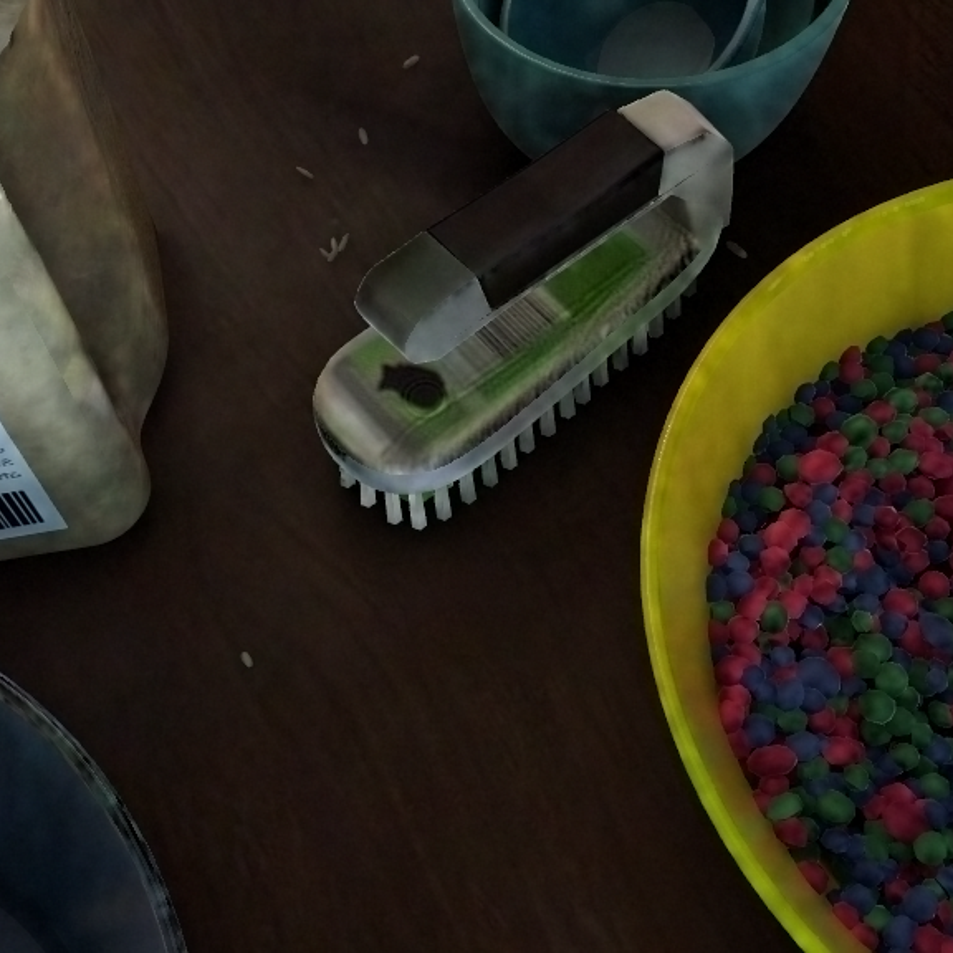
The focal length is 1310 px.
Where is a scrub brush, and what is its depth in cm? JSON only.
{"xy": [498, 305], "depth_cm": 25.7}
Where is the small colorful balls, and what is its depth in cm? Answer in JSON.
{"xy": [859, 523], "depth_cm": 24.3}
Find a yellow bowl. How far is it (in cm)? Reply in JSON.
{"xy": [932, 235], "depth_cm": 24.9}
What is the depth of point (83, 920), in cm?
23.7
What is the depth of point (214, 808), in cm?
26.9
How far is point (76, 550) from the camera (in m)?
0.30
